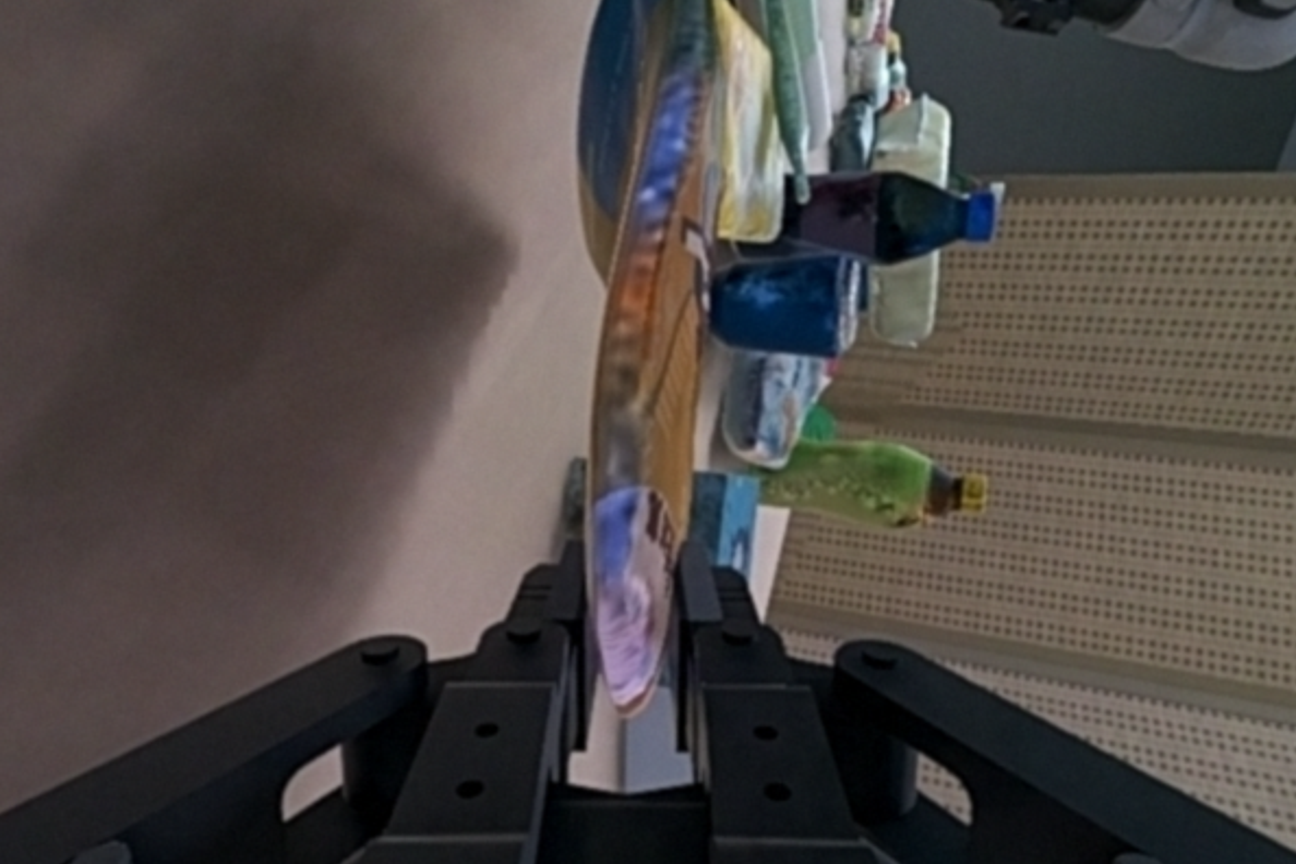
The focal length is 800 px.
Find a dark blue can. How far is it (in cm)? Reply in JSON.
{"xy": [793, 293], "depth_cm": 47.7}
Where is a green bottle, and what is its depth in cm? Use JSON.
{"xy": [812, 474], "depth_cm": 63.9}
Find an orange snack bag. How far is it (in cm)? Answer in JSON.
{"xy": [677, 132], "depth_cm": 13.9}
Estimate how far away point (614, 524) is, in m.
0.107
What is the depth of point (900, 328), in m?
1.135
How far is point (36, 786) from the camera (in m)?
0.136
